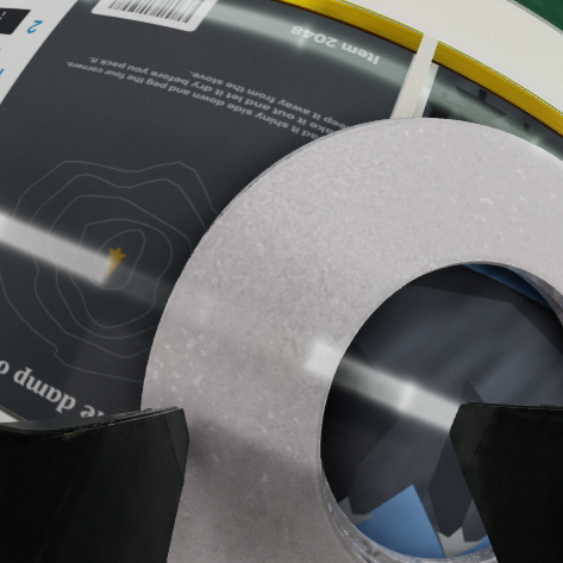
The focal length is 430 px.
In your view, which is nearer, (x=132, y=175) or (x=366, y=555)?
(x=366, y=555)

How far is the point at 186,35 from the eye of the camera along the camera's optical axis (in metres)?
0.148

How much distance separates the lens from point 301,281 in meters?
0.114

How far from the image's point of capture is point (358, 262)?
11.6 cm

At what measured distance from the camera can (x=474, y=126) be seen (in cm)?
12.8

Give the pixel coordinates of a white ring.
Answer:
[257,406]

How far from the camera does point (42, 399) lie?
11.9cm

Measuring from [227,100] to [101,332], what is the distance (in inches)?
3.51

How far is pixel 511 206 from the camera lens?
0.123 m

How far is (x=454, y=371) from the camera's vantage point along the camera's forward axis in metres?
0.130

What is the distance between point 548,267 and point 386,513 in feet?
0.311

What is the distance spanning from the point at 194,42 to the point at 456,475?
0.182 meters

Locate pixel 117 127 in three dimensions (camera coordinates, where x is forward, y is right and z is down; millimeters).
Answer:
(138, -57, -55)

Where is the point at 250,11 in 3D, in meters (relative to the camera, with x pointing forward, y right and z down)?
(0.152, -0.012, -0.110)

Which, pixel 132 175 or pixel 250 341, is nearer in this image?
pixel 250 341

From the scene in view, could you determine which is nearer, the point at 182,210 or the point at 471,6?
the point at 182,210

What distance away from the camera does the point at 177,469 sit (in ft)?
0.288

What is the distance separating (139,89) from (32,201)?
0.180 feet
